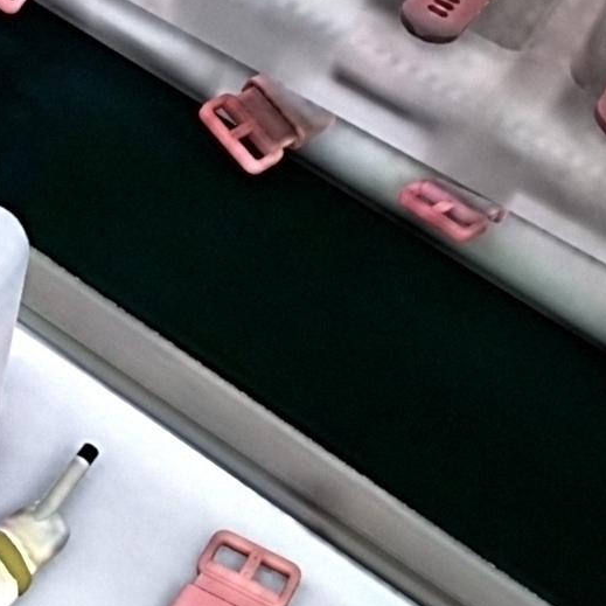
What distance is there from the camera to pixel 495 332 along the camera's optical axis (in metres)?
0.503

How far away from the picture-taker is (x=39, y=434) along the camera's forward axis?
1.500 feet

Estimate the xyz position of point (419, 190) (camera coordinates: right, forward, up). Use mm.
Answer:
(34, 495, 33)

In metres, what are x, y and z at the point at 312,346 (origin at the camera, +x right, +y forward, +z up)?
(0.003, 0.484, -0.012)

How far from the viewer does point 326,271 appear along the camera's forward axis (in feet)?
1.641

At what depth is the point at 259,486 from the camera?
1.510 feet

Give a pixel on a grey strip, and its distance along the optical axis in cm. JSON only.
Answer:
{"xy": [133, 350], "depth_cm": 46.2}

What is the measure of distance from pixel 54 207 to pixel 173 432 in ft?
0.253

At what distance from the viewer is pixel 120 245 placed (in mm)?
487

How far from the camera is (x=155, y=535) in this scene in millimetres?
450

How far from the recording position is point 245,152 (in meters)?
0.479

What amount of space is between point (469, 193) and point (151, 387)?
0.113m

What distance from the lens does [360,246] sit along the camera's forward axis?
1.667ft
